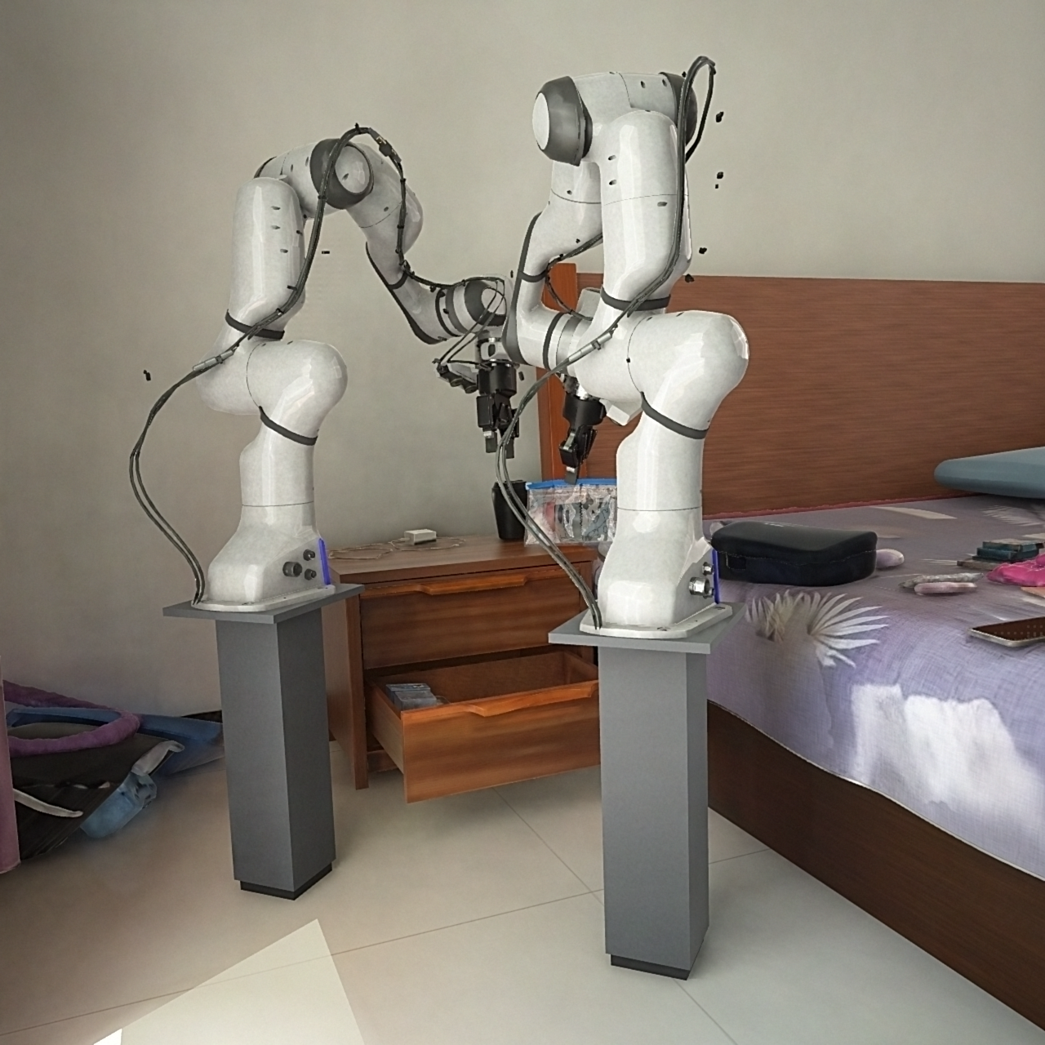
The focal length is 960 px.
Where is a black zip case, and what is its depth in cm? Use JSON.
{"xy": [789, 548], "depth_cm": 153.8}
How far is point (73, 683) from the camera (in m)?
2.019
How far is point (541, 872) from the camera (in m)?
1.543
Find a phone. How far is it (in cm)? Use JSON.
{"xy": [1008, 635], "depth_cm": 115.1}
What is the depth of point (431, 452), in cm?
226.1
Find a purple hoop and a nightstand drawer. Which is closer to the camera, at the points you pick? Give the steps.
Purple hoop: at (39, 746), depth ≈ 167.7 cm
Nightstand drawer: at (419, 611), depth ≈ 189.7 cm
Depths: 167.7 < 189.7
Closer: purple hoop
